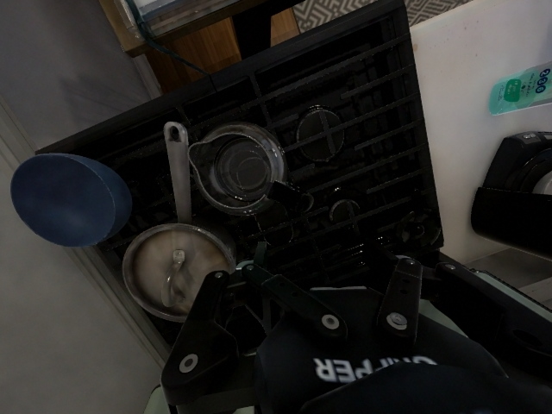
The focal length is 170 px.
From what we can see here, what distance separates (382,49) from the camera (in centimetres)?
32.0

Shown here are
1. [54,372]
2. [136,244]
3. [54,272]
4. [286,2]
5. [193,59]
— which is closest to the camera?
[136,244]

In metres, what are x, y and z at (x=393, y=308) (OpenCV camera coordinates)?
(0.048, 0.041, 0.069)

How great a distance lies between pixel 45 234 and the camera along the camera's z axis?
0.307 meters

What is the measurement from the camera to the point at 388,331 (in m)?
0.061

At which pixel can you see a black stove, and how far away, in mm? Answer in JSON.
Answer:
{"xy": [111, 131], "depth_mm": 329}

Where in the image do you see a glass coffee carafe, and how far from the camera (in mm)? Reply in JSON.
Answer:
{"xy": [246, 175], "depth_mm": 358}

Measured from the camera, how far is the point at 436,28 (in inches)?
13.57

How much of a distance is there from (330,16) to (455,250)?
4.747 ft

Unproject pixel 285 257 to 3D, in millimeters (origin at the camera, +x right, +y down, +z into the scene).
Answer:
(28, 142, 482)

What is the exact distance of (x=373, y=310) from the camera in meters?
0.076

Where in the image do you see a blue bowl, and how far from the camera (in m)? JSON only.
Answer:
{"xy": [55, 191], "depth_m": 0.332}

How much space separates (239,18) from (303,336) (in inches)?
24.91

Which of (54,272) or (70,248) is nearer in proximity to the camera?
(54,272)

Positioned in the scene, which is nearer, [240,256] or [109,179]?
[109,179]

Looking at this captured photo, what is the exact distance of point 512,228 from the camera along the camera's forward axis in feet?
1.209

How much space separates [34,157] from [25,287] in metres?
0.248

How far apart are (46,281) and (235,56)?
1.365 metres

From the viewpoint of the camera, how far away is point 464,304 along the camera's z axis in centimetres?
9.6

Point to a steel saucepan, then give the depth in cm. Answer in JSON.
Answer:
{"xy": [178, 149], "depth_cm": 24.1}

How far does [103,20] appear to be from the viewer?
0.839 m
